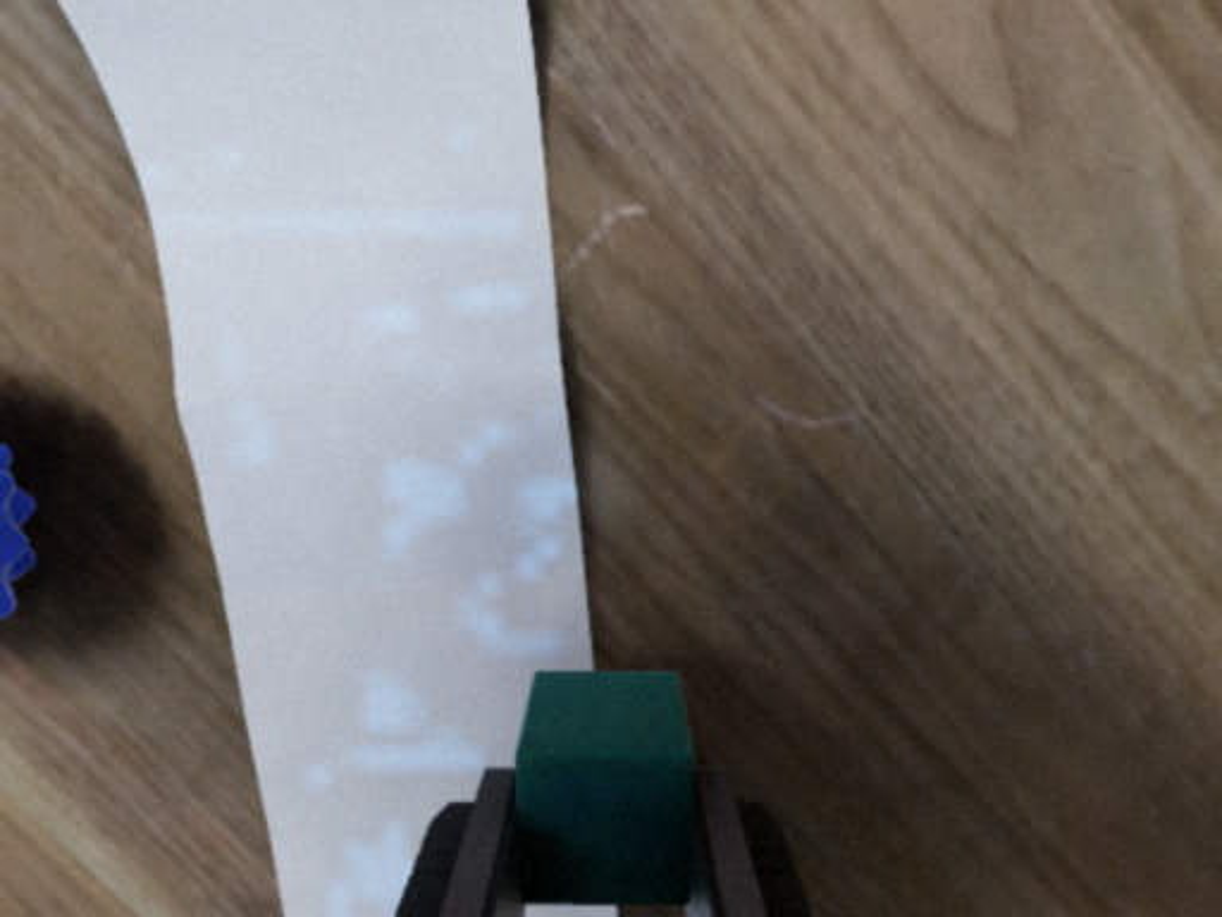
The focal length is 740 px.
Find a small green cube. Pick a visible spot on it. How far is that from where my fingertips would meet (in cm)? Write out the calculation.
Where the fingertips would meet: at (605, 844), depth ≈ 11.7 cm
Small green cube: at (593, 753), depth ≈ 10.7 cm
Ahead = object depth − fingertip depth = 10.7 − 11.7 = -1.0 cm
Right of the fingertips ≈ -0.2 cm
Down from the fingertips ≈ -1.8 cm
Straight-line distance = √(ahead² + right² + down²) = √((-1.0)² + (-0.2)² + (-1.8)²) = 2.1 cm
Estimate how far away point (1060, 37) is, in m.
0.141
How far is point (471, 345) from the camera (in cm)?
14.8
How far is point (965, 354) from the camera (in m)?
0.152
